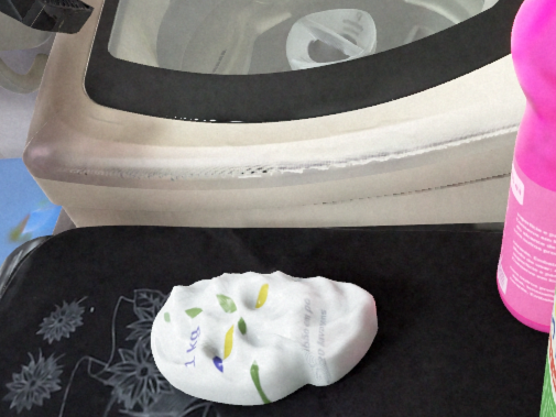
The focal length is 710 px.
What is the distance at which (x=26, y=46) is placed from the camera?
1209 millimetres

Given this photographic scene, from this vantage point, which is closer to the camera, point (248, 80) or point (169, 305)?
point (169, 305)

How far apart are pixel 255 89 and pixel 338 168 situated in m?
0.12

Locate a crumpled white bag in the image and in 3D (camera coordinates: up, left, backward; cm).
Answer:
(225,321), at (-6.7, 3.1, -42.5)

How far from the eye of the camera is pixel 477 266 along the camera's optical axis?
474mm

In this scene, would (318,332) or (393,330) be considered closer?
(318,332)

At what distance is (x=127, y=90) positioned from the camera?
74.8 centimetres

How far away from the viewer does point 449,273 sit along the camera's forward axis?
476mm

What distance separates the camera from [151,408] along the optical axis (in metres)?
0.46

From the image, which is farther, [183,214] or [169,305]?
[183,214]

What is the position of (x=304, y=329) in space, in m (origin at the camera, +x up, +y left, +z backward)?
(-0.069, -0.015, -0.410)

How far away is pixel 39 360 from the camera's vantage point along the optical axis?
0.50m

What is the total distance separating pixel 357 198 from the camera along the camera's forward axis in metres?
0.70

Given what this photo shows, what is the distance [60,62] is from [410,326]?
52.3 cm

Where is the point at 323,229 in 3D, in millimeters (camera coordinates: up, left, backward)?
(-15, -33, -524)

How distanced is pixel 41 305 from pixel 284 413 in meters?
0.21

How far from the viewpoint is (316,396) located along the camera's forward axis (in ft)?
1.44

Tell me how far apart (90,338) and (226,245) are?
0.378 feet
